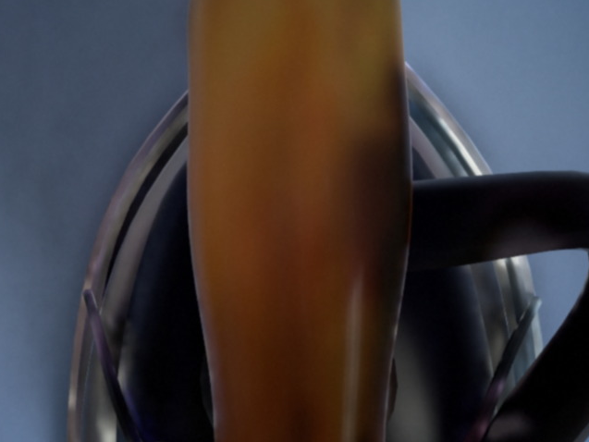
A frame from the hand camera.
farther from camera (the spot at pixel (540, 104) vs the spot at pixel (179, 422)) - the spot at pixel (540, 104)
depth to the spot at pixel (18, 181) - 0.169 m
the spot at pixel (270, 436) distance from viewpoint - 0.063 m
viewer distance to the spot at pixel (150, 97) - 0.166 m
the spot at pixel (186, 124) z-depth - 0.160 m
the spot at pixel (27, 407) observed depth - 0.176 m
